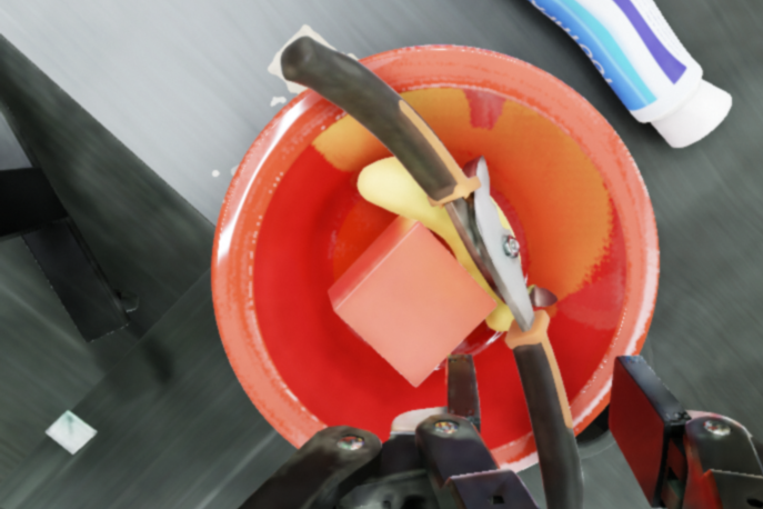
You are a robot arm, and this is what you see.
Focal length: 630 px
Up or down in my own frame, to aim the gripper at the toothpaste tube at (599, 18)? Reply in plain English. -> The gripper should go up.
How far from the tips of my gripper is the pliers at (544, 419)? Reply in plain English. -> I estimate 8.7 cm.
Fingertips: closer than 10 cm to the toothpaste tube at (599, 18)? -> No.
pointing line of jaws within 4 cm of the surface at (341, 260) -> No.
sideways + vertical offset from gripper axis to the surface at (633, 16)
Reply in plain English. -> Go 5.0 cm right and 10.4 cm up.
